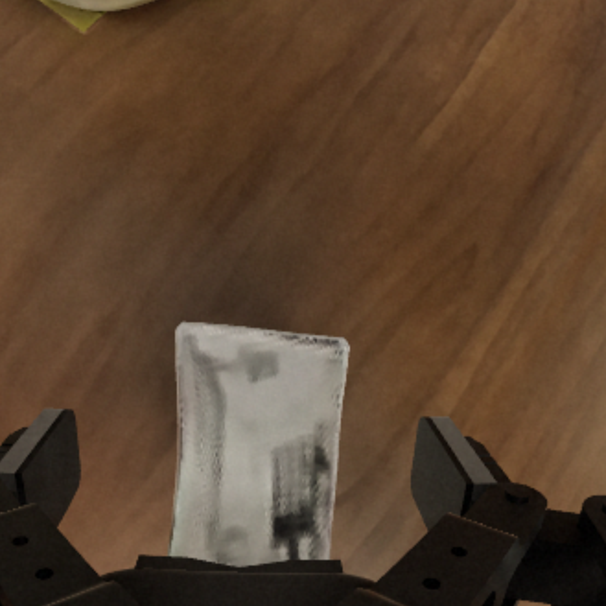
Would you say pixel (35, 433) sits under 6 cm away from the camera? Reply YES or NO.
NO
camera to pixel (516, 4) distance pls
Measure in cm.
28.4 cm
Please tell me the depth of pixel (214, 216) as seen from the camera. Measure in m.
0.249 m
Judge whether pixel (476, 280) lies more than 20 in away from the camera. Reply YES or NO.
NO
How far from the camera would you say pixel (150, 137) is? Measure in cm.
25.3 cm
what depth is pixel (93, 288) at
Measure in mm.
239 mm
